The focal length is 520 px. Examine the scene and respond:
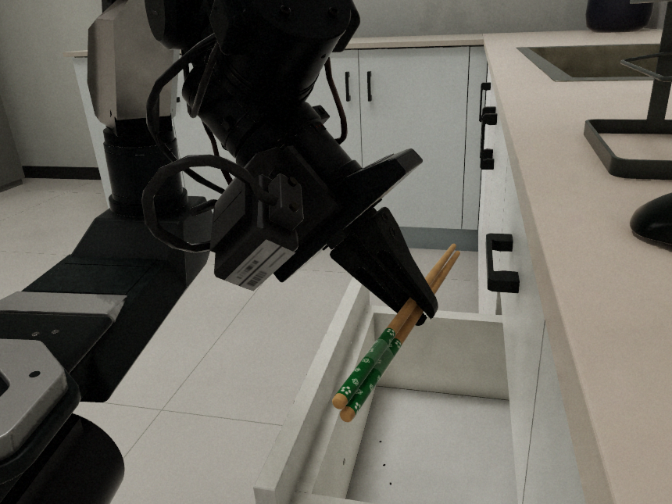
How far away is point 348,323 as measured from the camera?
1.996 ft

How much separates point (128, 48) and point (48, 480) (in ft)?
1.243

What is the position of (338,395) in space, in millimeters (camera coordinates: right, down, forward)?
(1, 65, 235)

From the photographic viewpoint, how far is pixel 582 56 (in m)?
1.141

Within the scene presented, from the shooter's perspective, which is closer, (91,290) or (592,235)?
(592,235)

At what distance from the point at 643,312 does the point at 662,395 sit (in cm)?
3.7

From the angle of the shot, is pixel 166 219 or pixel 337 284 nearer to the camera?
pixel 166 219

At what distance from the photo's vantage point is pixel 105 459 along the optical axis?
430mm

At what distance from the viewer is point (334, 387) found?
0.556 m

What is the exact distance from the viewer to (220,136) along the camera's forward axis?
0.323m

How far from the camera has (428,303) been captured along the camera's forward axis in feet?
1.064

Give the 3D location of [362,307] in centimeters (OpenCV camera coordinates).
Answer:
(3.5, 7.4, 68.8)

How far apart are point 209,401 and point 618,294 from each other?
130.4cm

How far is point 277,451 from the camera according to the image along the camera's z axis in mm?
427

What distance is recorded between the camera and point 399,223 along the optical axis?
2.034m

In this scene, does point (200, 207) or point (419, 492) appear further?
point (419, 492)

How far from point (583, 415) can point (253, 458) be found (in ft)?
3.758

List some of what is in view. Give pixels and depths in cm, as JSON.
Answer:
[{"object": "wooden chopsticks", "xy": [380, 362], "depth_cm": 26.8}]
